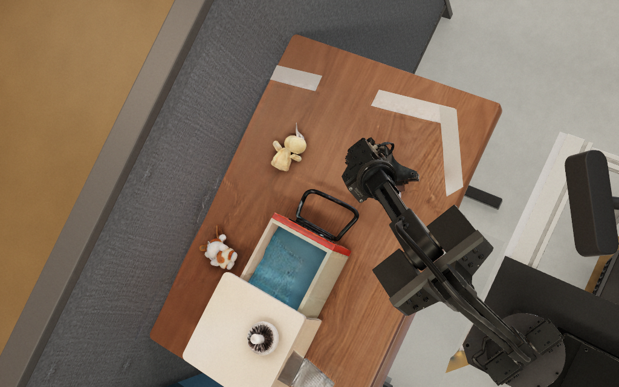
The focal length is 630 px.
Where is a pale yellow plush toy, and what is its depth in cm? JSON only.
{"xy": [279, 162], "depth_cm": 107.1}
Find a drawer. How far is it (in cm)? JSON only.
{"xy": [308, 231], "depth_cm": 96.1}
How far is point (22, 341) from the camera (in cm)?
88.6
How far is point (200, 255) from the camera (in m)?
1.113
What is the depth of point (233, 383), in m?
0.935
